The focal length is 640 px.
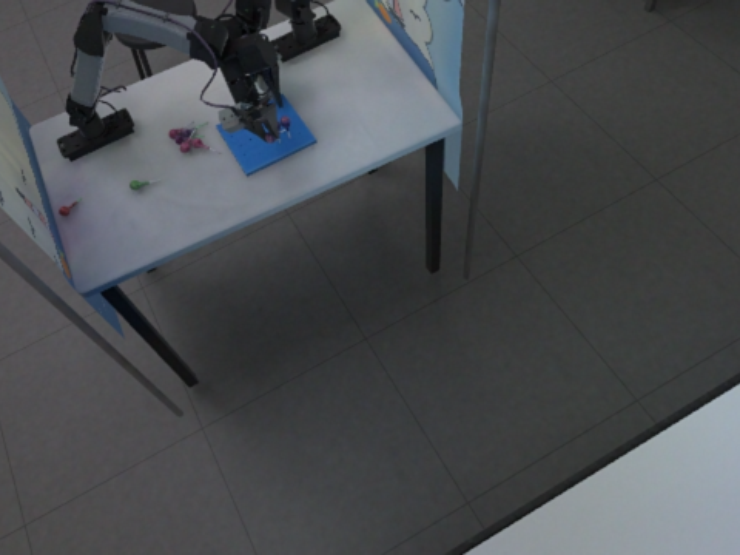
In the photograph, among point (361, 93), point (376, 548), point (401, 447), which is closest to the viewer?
point (361, 93)

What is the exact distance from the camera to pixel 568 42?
107.12 inches

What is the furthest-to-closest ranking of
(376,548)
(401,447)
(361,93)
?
1. (401,447)
2. (376,548)
3. (361,93)

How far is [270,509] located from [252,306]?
27.15 inches

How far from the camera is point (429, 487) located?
187.7cm

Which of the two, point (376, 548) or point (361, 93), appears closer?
point (361, 93)

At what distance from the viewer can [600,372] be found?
2.010m

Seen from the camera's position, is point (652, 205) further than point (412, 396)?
Yes

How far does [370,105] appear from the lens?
163.5 cm

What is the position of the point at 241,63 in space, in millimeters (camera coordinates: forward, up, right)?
(1327, 448, -270)

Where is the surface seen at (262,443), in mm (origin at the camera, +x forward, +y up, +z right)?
(1977, -517, -335)

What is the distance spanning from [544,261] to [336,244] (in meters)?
0.729

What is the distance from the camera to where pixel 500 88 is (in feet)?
8.612

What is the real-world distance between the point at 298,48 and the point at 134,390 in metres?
1.218

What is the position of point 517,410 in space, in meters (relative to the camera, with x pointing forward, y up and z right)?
(1.970, -0.406, 0.447)

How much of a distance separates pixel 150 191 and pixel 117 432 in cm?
89.9

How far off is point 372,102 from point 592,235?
1.026 metres

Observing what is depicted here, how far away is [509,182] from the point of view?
239.1cm

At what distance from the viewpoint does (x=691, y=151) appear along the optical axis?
2.393 metres

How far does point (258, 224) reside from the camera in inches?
94.09

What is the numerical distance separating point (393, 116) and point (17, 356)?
62.24 inches

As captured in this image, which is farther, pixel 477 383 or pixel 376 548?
pixel 477 383

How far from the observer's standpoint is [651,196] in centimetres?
231.2
